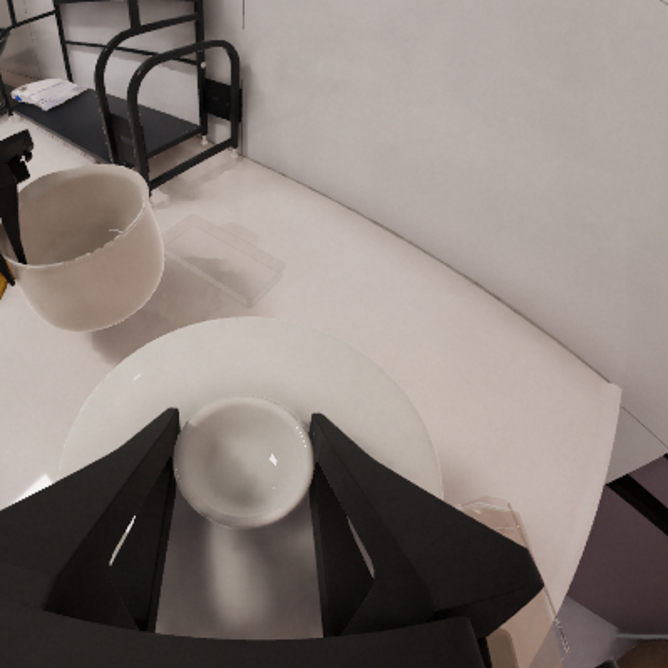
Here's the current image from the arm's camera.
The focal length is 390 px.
How far do you reckon the black metal shelf at 151,134 is from the white round pot at 72,245? Roughly is fine. -> around 0.30m
distance pixel 22,503 and pixel 303,513
Roughly is fine. -> around 0.08m
how far between pixel 153,554 and pixel 570,591
Roughly is fine. -> around 1.42m
Relative to the camera, is the white round pot at 72,245 farther off than the black metal shelf at 151,134? -> no
